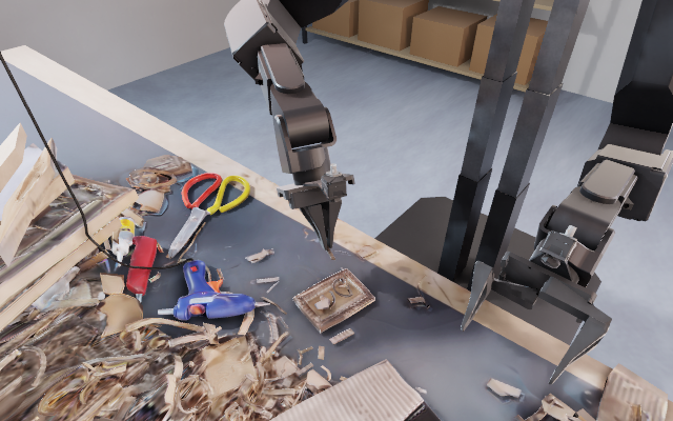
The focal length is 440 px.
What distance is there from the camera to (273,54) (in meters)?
0.689

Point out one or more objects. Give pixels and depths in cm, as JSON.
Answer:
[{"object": "blue hot glue gun", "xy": [205, 292], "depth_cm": 61.8}, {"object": "brown scrap", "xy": [153, 184], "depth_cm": 84.1}]

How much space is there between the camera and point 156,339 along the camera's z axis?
57.6cm

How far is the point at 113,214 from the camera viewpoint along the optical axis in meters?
0.631

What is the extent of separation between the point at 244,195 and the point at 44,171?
319 millimetres

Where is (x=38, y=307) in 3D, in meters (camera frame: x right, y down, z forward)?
(-0.410, 0.134, 0.605)

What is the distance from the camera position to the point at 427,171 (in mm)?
2129

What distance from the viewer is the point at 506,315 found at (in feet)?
2.038

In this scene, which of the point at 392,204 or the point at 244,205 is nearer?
the point at 244,205

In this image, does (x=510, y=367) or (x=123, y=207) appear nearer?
(x=510, y=367)

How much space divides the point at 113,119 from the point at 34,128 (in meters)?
0.172

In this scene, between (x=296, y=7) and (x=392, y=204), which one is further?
(x=392, y=204)

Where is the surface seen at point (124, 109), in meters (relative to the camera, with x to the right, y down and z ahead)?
(-0.530, -0.251, 1.102)

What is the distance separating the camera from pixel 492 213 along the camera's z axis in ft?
3.449

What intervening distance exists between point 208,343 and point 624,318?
1444 mm

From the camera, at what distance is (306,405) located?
0.503 metres

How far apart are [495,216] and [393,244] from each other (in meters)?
0.396

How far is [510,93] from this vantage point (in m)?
0.951
